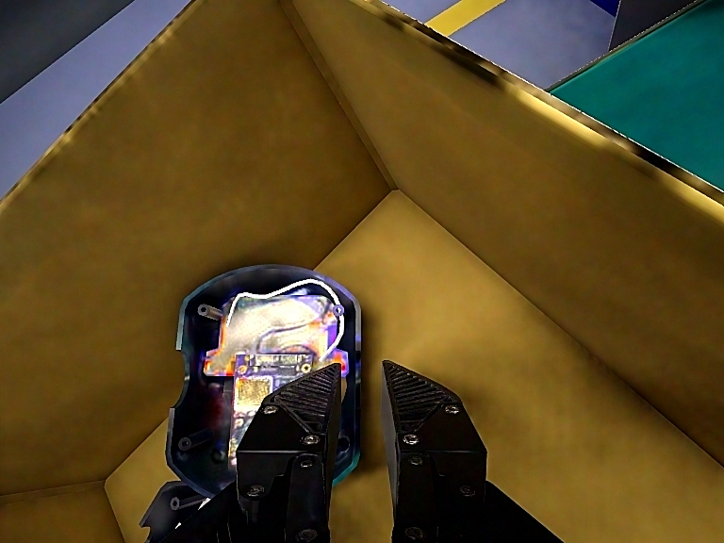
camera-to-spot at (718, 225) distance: 2.7 in
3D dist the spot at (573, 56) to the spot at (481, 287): 46.0 in
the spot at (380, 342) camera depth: 9.1 in
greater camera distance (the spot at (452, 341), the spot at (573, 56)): The spot at (573, 56)
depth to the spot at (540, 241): 5.4 in
